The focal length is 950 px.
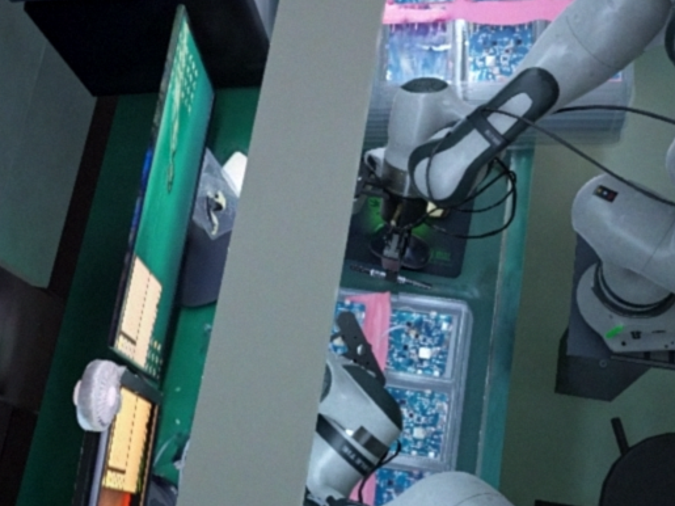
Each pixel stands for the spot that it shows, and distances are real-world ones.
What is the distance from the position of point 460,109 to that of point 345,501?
1.950 ft

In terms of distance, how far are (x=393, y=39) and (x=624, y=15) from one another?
0.559 meters

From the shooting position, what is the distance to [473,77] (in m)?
1.610

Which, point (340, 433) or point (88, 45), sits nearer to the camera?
point (340, 433)

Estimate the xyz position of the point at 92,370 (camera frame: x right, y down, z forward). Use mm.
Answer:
(-335, 160, 1286)

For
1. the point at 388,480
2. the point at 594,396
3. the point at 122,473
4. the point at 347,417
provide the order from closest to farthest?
the point at 347,417
the point at 122,473
the point at 388,480
the point at 594,396

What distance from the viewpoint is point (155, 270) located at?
1.528m

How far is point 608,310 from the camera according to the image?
157.1 centimetres

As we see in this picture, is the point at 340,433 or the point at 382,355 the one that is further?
the point at 382,355

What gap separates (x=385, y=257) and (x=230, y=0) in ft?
1.671

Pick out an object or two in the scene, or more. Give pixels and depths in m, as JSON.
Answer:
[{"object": "clear board tray", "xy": [463, 337], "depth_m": 1.622}, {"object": "pink foam strip", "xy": [522, 9], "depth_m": 1.619}]

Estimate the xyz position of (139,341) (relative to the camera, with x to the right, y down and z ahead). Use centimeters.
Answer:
(-31.2, 13.9, 148.6)

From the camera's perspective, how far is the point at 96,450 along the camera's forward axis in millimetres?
1383

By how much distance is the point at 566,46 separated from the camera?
121.7cm

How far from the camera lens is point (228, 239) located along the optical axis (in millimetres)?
1799

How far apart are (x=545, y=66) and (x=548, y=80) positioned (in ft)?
0.067

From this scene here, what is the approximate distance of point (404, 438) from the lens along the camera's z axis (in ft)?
5.338

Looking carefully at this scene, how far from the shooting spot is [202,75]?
1685 mm
